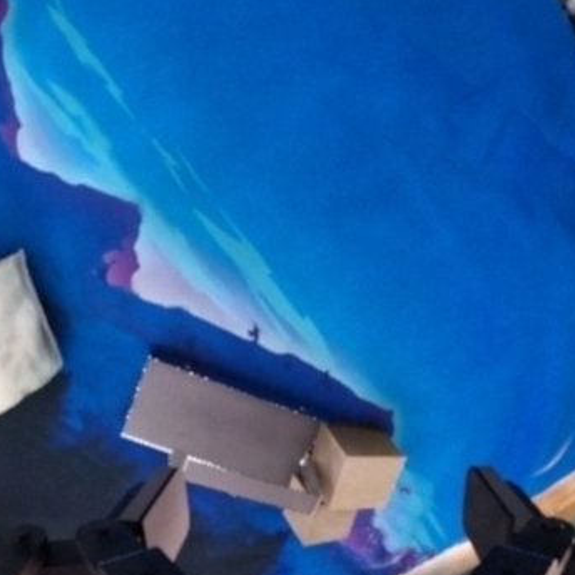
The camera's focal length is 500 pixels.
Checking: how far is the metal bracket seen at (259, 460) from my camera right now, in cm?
44.8cm

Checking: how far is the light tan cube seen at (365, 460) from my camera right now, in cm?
39.3cm

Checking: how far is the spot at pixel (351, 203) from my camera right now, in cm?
40.0cm

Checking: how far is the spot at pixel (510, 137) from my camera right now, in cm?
39.4cm

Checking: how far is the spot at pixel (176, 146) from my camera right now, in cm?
37.3cm

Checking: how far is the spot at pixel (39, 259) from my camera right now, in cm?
38.1cm

